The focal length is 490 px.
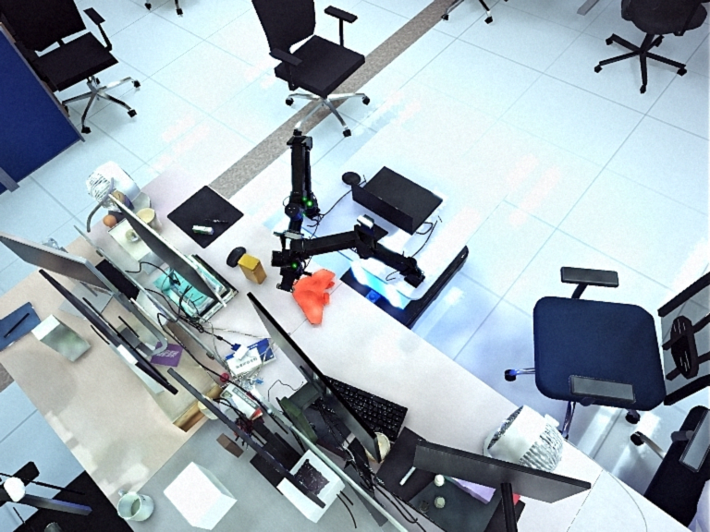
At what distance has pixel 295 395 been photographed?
1.50 m

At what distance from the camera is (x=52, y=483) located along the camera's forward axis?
8.253 feet

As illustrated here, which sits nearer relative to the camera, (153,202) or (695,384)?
(695,384)

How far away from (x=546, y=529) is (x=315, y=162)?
8.768 ft

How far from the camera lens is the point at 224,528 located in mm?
1662

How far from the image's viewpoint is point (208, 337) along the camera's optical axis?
80.38 inches

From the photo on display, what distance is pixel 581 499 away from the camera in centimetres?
162.1

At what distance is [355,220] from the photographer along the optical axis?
90.55 inches

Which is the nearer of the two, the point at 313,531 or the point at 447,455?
the point at 447,455

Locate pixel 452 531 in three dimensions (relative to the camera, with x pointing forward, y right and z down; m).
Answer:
(1.481, 0.292, 0.796)

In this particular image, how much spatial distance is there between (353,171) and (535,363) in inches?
49.12

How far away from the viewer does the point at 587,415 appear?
247.6 cm

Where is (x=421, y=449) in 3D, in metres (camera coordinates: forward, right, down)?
(1.218, 0.163, 0.452)

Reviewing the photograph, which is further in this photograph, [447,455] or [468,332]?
[468,332]

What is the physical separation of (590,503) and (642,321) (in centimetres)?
96.9

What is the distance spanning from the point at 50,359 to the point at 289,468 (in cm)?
112.6

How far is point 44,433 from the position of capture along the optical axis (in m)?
2.65
